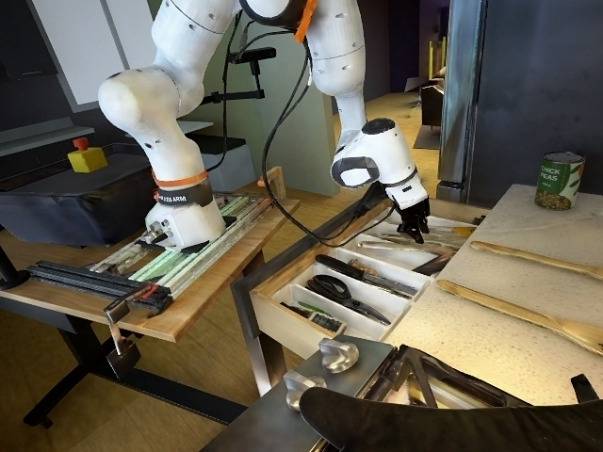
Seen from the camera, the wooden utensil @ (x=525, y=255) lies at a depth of sixty-two centimetres.
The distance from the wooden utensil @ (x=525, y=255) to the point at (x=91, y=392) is one hundred eighty-nine centimetres.
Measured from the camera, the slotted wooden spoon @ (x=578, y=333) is forty-six centimetres away.
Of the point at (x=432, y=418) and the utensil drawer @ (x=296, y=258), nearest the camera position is the point at (x=432, y=418).
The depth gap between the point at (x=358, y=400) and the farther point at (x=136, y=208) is fifty-five centimetres.
